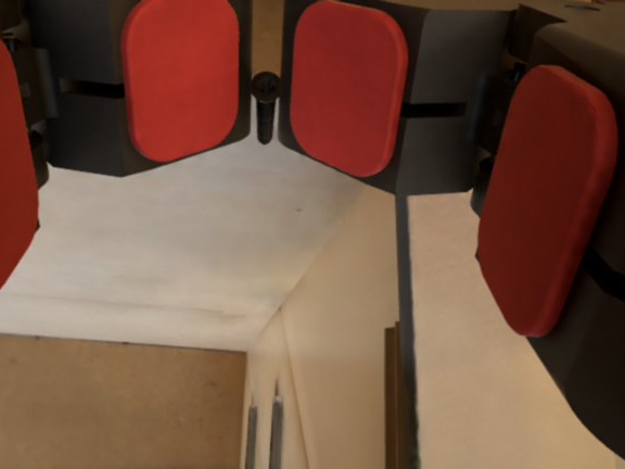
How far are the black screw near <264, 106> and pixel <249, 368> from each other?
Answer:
Best guess: 82.2 cm.
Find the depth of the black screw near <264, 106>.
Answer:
About 15.0 cm.
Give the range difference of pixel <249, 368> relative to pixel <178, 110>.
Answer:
Roughly 80.5 cm farther from the camera.
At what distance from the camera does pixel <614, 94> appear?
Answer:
Its depth is about 6.4 cm.
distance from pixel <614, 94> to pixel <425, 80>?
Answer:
About 4.9 cm apart.
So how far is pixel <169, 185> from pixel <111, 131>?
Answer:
Just about 28.9 cm.
